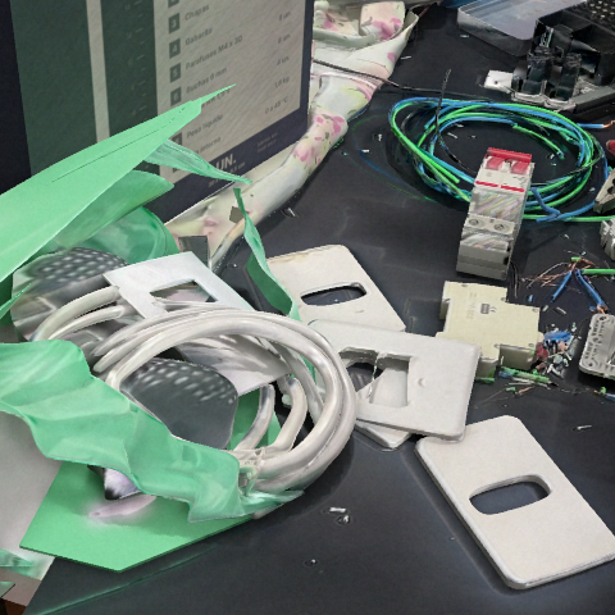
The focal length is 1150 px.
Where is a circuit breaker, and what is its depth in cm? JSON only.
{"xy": [492, 180], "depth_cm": 82.2}
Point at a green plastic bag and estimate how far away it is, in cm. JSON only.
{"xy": [89, 194], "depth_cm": 61.3}
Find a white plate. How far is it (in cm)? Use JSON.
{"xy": [429, 364], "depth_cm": 74.3}
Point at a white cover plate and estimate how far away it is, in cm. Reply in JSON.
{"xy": [564, 538], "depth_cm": 64.6}
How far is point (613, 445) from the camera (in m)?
0.710
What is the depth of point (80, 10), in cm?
72.5
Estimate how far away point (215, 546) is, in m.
0.656
